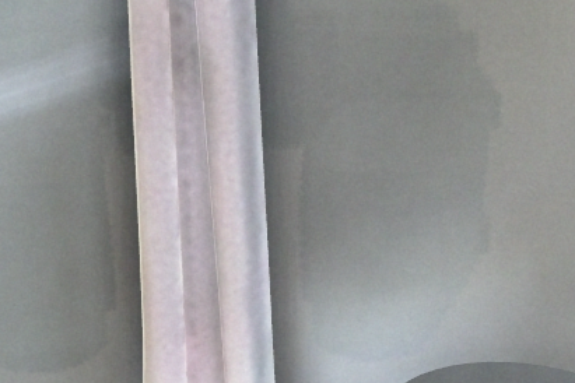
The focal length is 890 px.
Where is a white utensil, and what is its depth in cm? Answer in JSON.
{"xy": [186, 172], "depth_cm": 9.2}
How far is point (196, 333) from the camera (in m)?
0.10
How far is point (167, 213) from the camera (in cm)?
9.2
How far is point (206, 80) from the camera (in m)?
0.09
